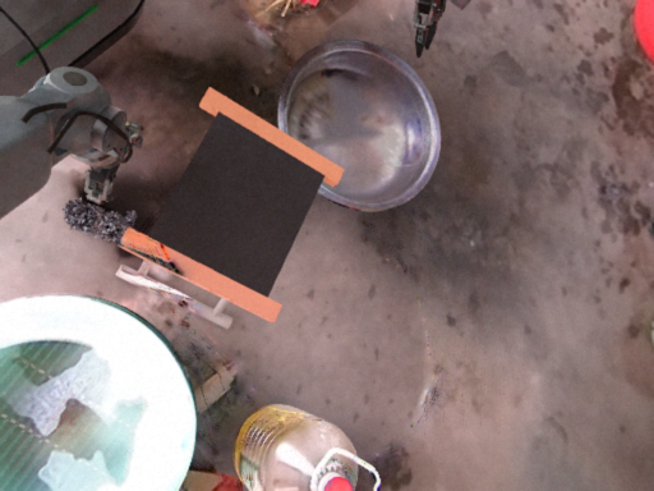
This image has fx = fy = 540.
Q: distance between pixel x=130, y=9 and the small stand seen at x=230, y=201?
=> 46.4 cm
Distance of pixel x=67, y=90 from the lens?
=> 61.7 cm
Which is further off, the oil jug seen at x=308, y=460 or pixel x=312, y=74?
=> Pixel x=312, y=74
Given 110 cm, is pixel x=245, y=159 nearer the camera than that? Return a boolean.
=> True
Quick one: depth of the small stand seen at x=230, y=201?
=> 79.2 cm
Need depth of pixel x=139, y=334 from the camera.
=> 87.3 cm
Tell me how far into the scene pixel x=250, y=450 sits, measured from the camera.
=> 95.0 cm
How far is pixel x=130, y=9 from where the picture was taken?
=> 98.0 cm
